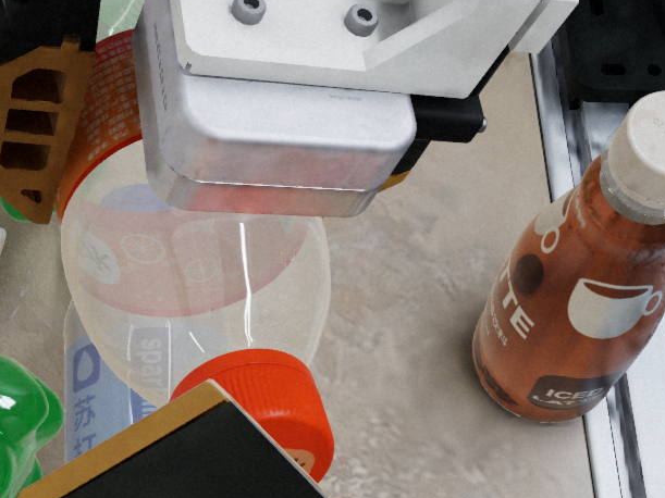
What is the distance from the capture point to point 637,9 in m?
0.601

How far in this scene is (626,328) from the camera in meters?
0.460

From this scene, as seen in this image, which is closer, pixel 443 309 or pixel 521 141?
pixel 443 309

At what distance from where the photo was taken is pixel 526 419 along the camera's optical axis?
534 mm

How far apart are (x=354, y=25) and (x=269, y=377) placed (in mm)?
72

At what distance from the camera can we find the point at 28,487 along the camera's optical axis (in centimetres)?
19.8

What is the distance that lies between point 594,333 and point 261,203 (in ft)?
0.794

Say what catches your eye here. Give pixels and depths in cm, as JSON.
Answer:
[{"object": "brown plastic bottle", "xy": [591, 318], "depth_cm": 45.5}]

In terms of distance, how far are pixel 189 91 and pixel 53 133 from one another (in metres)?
0.086

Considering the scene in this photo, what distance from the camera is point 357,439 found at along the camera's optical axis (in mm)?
523

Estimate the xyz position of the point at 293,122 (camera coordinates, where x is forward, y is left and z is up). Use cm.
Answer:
(22.9, 0.6, 2.1)

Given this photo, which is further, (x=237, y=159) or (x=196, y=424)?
(x=237, y=159)

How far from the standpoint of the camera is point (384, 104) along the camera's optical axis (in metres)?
0.238

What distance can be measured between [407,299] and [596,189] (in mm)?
143

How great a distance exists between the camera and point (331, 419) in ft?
1.726

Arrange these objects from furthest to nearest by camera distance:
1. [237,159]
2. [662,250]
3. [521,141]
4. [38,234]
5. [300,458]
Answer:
[521,141] > [38,234] > [662,250] > [300,458] > [237,159]

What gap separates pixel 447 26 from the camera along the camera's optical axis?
22.5cm

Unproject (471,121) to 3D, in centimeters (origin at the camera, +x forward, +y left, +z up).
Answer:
(24.9, -2.5, 2.3)
